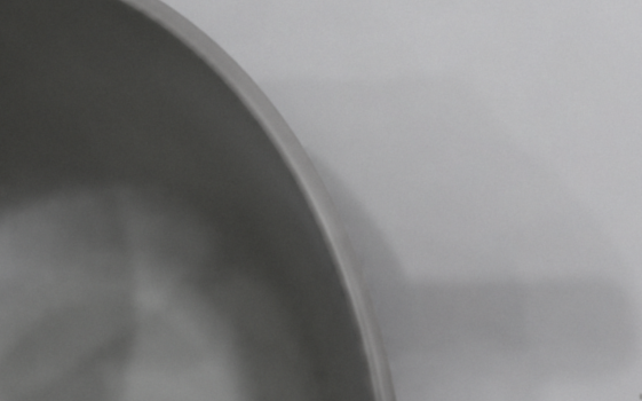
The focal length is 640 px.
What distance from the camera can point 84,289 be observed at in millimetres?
209

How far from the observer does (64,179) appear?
0.201 metres

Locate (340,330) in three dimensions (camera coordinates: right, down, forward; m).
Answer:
(0.004, 0.030, 0.144)

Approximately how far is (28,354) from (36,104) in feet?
0.276

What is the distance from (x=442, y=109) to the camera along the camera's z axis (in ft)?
0.641

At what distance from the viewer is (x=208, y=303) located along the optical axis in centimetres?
19.4

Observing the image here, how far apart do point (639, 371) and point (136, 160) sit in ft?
0.488

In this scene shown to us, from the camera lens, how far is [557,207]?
179 millimetres

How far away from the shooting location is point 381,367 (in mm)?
90

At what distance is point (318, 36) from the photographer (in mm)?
213

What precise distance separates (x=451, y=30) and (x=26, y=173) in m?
0.139

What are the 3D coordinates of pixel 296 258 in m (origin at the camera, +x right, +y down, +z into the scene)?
(-0.006, 0.014, 0.159)

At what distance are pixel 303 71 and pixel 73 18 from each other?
85 mm

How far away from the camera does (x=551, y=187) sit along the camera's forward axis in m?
0.181

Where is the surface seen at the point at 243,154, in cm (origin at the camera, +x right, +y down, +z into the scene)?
(-1.8, -1.0, 14.6)

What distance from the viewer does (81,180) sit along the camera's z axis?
200mm
